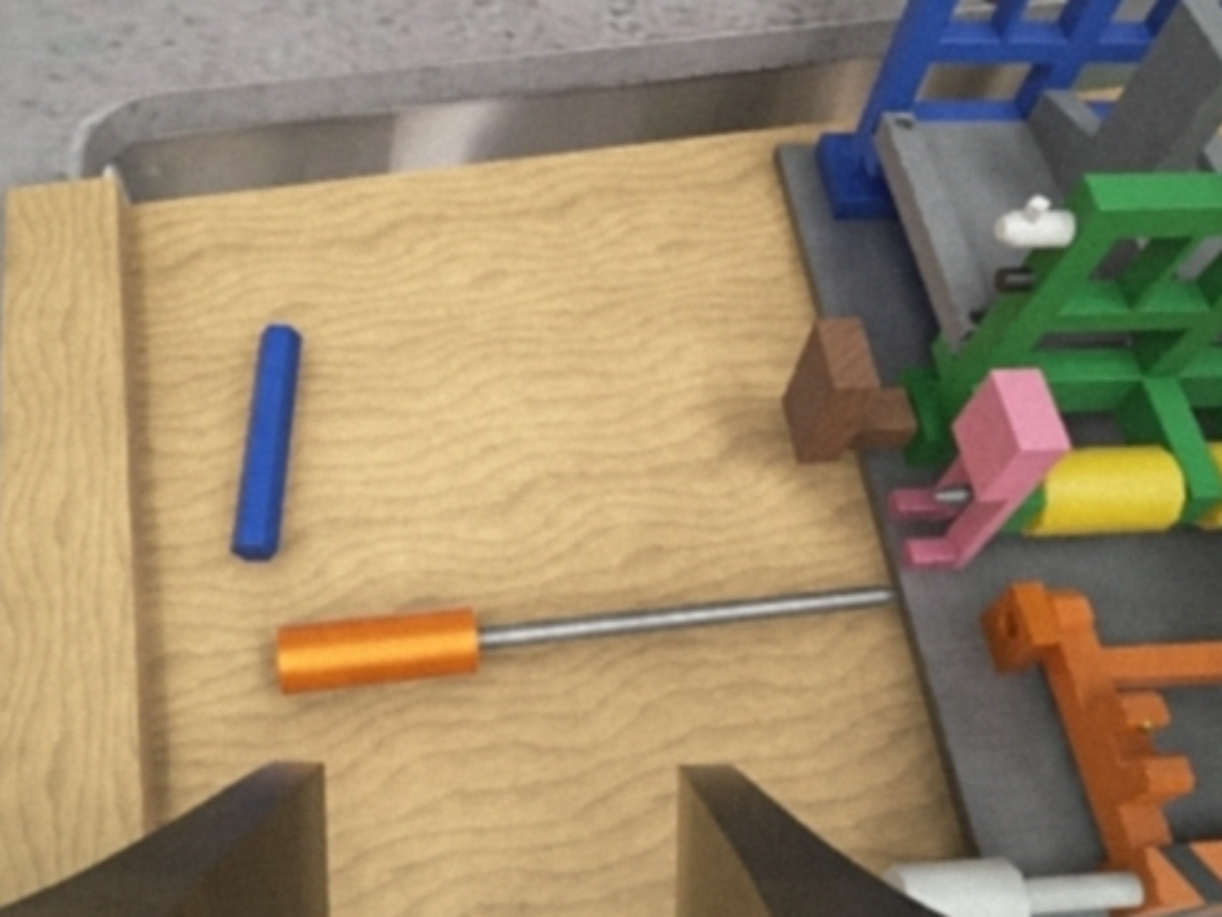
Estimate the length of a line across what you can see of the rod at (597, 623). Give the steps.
Real size: about 16.1 cm
Edges: (277, 660), (896, 590)
Size in the image = sqrt((896 - 277)^2 + (660 - 590)^2) = 623 px
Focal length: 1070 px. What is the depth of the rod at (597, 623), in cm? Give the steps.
Depth = focal length * real size / size in the image = 1070 * 16.1 / 623 = 27.7 cm
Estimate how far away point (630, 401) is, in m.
0.323
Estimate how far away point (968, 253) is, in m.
0.301
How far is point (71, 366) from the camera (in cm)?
30.1
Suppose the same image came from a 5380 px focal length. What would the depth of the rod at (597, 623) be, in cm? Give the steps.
Depth = focal length * real size / size in the image = 5380 * 16.1 / 623 = 139.0 cm
